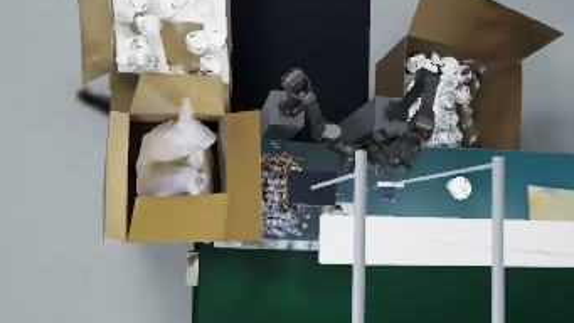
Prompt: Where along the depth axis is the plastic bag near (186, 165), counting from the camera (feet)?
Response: 7.4 ft

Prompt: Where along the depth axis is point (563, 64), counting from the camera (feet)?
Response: 11.3 ft

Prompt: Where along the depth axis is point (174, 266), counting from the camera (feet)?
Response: 10.1 ft

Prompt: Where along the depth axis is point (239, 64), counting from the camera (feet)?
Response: 10.5 ft

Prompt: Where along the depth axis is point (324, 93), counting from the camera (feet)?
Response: 10.7 ft

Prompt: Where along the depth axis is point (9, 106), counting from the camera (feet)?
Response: 10.0 ft

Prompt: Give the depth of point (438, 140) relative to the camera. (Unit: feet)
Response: 9.5 ft

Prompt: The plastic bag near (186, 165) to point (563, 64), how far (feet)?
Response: 7.8 ft

